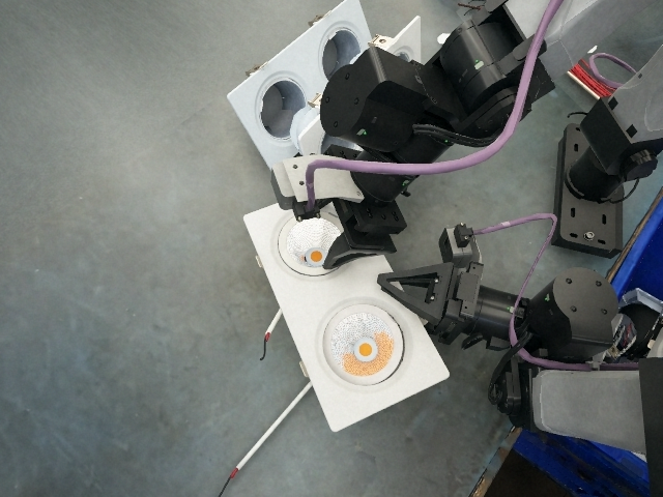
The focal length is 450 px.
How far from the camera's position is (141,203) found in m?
0.66

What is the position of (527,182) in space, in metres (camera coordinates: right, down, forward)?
(0.296, -0.099, 0.678)

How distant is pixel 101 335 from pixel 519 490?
1122mm

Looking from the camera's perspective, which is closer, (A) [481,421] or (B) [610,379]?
(B) [610,379]

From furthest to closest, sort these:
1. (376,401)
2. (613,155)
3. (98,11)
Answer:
(98,11), (613,155), (376,401)

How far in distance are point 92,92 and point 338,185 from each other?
0.55m

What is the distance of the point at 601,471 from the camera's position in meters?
0.62

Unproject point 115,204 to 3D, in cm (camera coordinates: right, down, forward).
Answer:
(-31.6, -6.4, 65.8)

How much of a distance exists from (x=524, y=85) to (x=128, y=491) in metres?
0.56

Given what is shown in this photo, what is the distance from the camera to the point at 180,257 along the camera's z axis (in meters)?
0.62

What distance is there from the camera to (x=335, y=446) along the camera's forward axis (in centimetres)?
52.2

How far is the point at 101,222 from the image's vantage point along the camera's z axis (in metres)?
0.65

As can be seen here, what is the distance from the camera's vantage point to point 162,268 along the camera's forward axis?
616mm

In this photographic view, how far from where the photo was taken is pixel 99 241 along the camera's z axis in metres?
0.63

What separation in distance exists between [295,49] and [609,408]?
0.56 metres

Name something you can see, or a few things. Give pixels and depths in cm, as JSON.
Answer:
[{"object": "white ring", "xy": [284, 230], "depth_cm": 53.7}]

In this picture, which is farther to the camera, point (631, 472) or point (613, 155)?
point (631, 472)

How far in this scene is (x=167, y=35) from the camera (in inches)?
31.77
